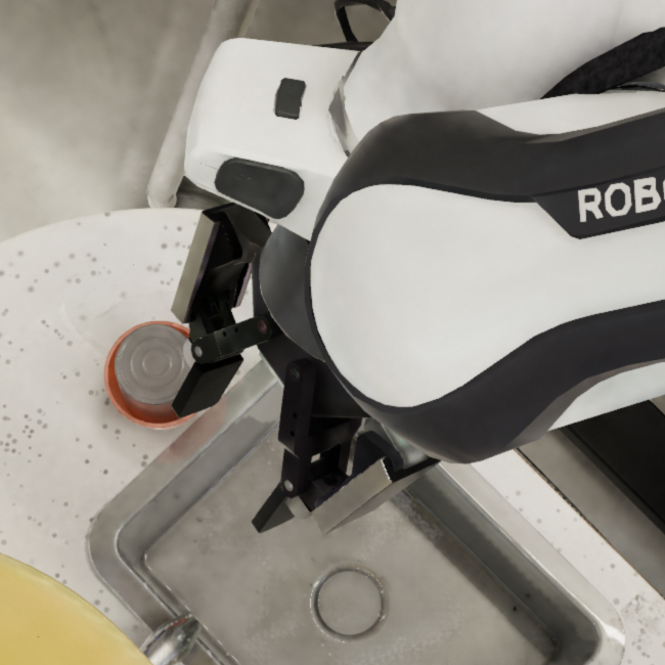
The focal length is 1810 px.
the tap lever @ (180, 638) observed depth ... 92.7 centimeters.
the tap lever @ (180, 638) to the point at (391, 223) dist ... 49.1 centimeters.
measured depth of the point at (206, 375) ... 77.9 centimeters.
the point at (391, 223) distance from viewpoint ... 48.4 centimeters.
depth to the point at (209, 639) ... 102.6 centimeters.
